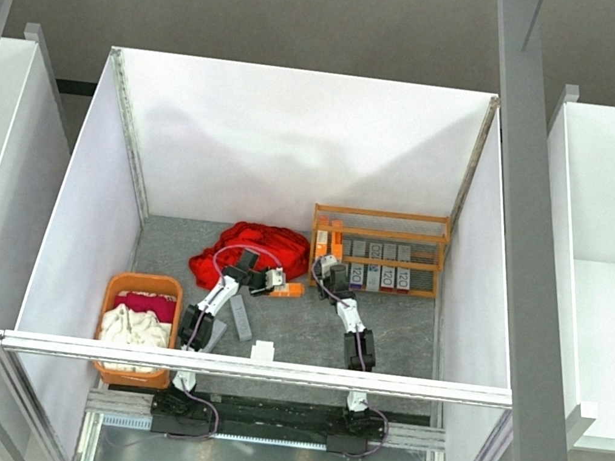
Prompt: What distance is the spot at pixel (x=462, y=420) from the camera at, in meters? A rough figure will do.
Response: roughly 3.1 metres

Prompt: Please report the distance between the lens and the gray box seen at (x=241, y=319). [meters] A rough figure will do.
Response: roughly 3.5 metres

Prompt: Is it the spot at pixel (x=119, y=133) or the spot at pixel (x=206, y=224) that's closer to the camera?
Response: the spot at pixel (x=119, y=133)

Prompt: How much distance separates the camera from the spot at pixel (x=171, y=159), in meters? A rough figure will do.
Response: roughly 3.5 metres

